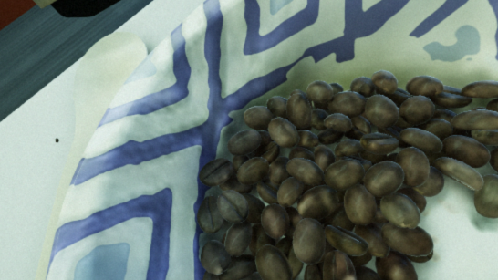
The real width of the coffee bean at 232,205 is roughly 10 mm.
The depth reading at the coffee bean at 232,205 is 70 mm.
